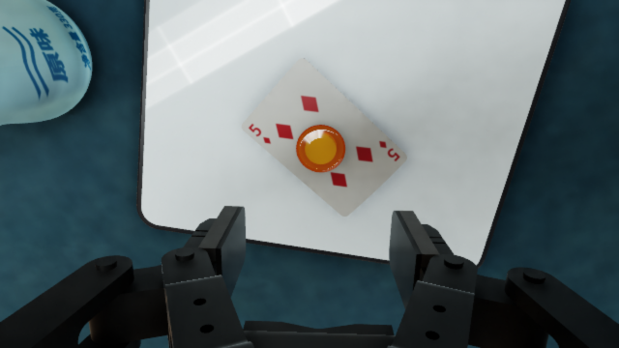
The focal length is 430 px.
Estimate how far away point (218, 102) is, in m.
0.25
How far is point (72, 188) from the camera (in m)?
0.28
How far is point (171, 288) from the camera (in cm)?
8.9
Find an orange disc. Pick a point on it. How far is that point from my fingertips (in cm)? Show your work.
Where the fingertips would meet: at (317, 236), depth: about 15.6 cm
Orange disc: at (321, 145), depth: about 24.5 cm
Ahead = object depth - fingertip depth = 24.5 - 15.6 = 8.9 cm
Right of the fingertips: about 0.4 cm
Down from the fingertips: about -3.9 cm
Straight-line distance = sqrt(ahead^2 + right^2 + down^2) = sqrt(8.9^2 + 0.4^2 + (-3.9)^2) = 9.7 cm
